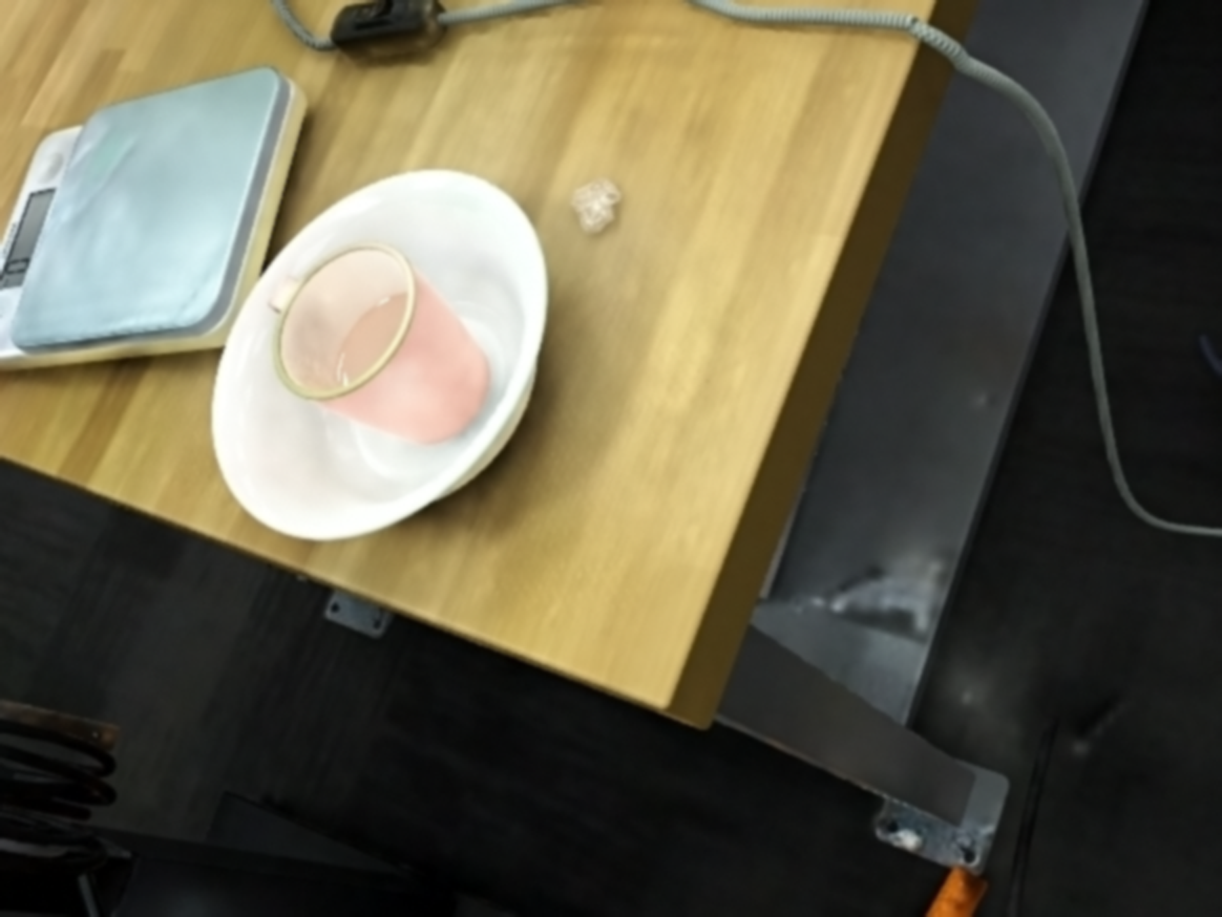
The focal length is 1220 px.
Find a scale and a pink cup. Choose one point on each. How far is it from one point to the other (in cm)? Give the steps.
Scale: at (180, 193), depth ≈ 61.3 cm
Pink cup: at (371, 350), depth ≈ 48.9 cm
Offset in the image plane ≈ 15.0 cm
Depth offset = 61.3 - 48.9 = 12.4 cm
Distance = sqrt(offset in the image plane^2 + depth offset^2) = sqrt(15.0^2 + 12.4^2) = 19.5 cm
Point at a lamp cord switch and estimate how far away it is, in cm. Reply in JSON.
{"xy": [401, 35], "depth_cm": 59.9}
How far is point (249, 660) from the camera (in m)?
1.49
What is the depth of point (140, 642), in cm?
158.6
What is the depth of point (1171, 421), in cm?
108.9
